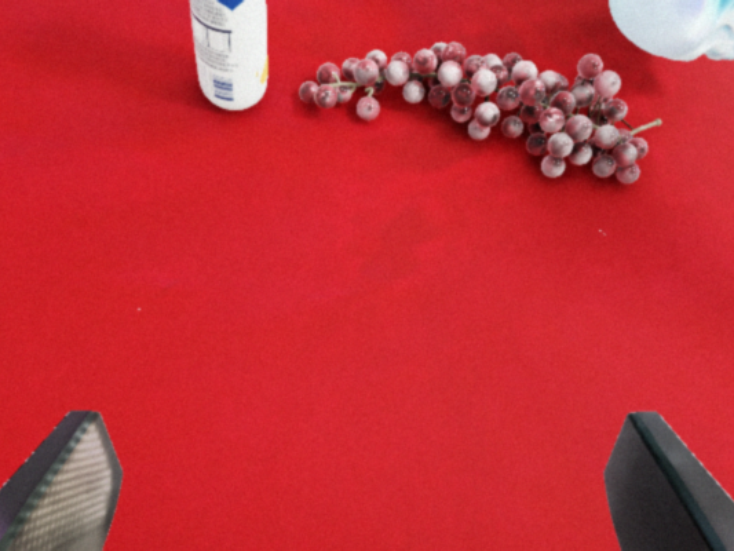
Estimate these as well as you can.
Depth reading at the surface at (10,13)? 0.483 meters.
Estimate the distance between the camera and the surface at (488,265). 0.447 meters.
Range to the surface at (635,497)? 0.114 meters.
How far off is the surface at (424,437) from whoever took this picture? 0.387 meters.
Ranking the surface at (674,256) and the surface at (226,409) by distance from the camera, which comes out farther? The surface at (674,256).
